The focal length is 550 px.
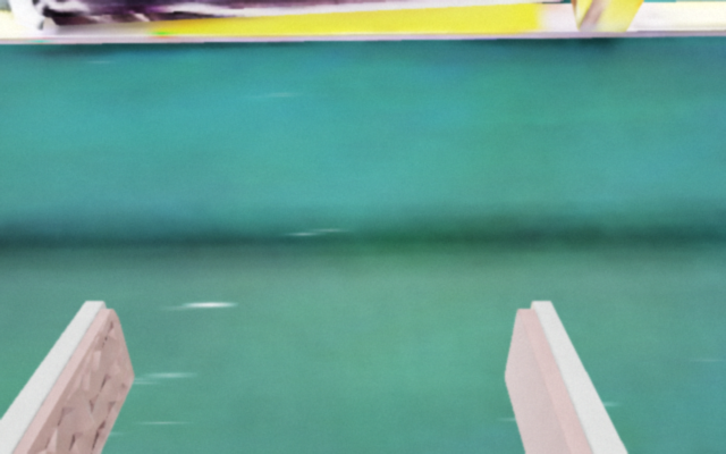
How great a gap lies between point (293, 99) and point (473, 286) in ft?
0.782

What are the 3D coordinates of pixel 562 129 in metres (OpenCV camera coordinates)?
(0.179, -0.087, 0.498)

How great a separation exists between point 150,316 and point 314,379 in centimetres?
13.6

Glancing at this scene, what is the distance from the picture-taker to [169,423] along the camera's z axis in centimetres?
38.7

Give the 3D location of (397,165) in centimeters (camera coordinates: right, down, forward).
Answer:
(3.0, -5.4, 48.2)

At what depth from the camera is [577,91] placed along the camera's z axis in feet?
1.699

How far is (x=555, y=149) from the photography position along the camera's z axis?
489 mm

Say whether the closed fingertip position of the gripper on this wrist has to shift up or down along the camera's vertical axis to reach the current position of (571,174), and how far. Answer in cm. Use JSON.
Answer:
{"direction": "up", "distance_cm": 6.9}

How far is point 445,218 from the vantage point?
459mm

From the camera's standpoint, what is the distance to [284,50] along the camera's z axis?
541 mm

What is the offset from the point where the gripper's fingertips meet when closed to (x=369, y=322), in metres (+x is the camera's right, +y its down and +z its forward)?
(0.013, 0.049, 0.308)

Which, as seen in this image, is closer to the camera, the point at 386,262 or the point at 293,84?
the point at 386,262

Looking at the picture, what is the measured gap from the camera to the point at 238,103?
1.679 ft

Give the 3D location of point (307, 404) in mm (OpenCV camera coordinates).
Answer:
(-39, 126, 393)

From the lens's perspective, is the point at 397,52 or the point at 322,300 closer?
the point at 322,300

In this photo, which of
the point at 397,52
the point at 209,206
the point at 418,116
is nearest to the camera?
the point at 209,206

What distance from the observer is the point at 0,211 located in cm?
46.2

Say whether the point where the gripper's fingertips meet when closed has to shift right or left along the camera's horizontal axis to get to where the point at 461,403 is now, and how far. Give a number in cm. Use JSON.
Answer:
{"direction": "right", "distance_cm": 7.8}

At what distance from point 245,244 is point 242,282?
1.27 inches

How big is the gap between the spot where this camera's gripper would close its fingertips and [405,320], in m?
0.315

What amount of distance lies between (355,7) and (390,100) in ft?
0.360

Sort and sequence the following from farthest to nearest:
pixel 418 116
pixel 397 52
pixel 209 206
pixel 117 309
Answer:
pixel 397 52
pixel 418 116
pixel 209 206
pixel 117 309

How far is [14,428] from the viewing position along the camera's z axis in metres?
0.081

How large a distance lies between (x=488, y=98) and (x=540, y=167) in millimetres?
85

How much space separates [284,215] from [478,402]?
0.690 feet

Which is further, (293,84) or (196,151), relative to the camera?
(293,84)

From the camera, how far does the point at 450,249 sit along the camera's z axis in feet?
1.464
